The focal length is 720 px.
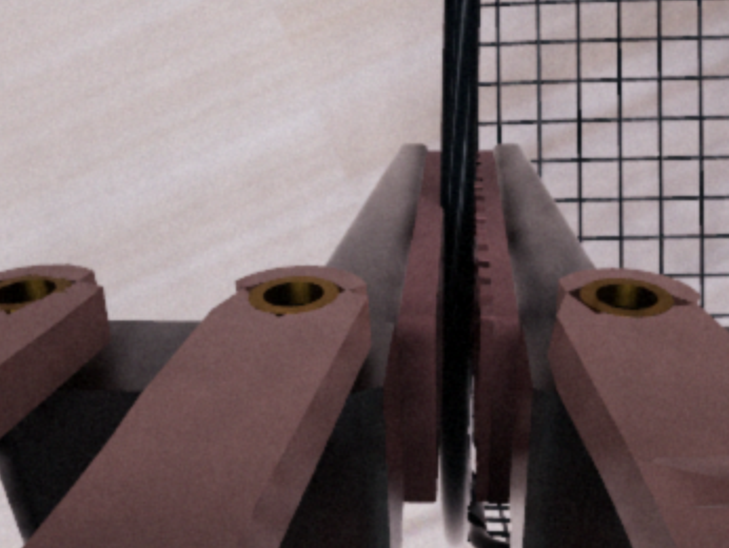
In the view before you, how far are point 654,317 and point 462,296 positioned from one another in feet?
0.138

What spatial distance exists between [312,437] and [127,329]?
0.94 inches

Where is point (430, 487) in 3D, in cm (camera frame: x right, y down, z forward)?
(0.6, 1.9, 6.4)

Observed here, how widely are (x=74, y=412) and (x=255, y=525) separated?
24 mm

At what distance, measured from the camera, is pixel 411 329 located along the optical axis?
58 millimetres

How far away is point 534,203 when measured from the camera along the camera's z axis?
0.081 meters

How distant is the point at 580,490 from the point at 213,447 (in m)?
0.026

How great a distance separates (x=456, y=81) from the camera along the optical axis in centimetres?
8.2

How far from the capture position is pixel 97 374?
5.0cm

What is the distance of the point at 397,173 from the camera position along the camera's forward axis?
94 millimetres

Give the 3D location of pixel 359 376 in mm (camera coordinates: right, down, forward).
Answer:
(0, 7, 48)

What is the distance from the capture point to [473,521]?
152 mm

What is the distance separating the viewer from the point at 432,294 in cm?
6.2

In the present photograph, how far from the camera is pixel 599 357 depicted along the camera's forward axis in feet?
0.128

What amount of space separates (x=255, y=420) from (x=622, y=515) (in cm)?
1.8

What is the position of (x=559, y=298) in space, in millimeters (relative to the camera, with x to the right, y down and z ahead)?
(13, 2, 49)

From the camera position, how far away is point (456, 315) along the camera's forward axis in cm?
8.5
